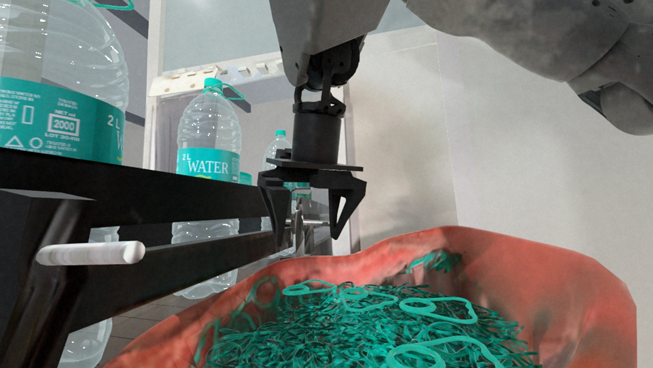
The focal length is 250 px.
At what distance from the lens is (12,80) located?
0.168m

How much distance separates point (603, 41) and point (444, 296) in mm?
382

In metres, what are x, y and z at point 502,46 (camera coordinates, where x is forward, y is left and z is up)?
(0.365, -0.266, 0.208)

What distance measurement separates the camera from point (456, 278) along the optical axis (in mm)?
268

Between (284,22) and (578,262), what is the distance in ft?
0.960

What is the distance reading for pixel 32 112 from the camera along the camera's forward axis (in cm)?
17.2

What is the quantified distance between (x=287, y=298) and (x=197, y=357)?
0.400 feet

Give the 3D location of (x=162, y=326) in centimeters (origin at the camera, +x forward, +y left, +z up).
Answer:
(25.9, 17.1, -14.8)

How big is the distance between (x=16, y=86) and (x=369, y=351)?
12.38 inches

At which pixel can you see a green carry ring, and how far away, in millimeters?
(301, 291), 290 millimeters

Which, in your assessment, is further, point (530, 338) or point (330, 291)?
point (330, 291)

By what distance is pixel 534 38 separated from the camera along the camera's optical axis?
332mm

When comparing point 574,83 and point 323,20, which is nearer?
point 323,20

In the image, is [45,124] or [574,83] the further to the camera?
[574,83]

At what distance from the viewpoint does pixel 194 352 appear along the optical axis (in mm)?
271

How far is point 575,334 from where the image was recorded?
0.124 m

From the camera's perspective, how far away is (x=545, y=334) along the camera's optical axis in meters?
0.156

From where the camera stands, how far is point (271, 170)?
0.992ft
